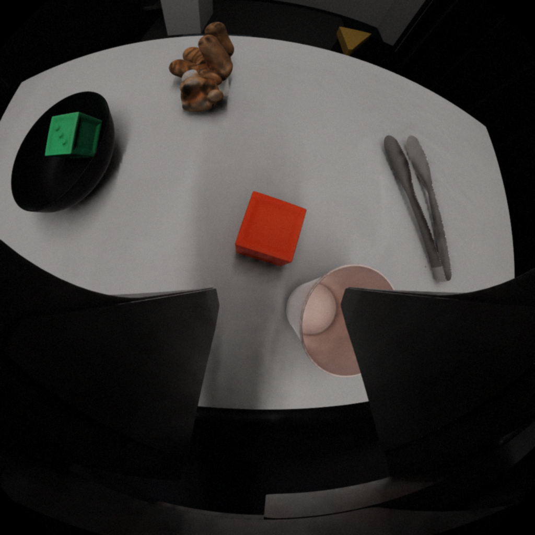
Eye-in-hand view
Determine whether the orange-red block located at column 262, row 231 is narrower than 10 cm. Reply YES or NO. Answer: YES
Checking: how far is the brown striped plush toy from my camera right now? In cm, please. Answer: 22.0 cm
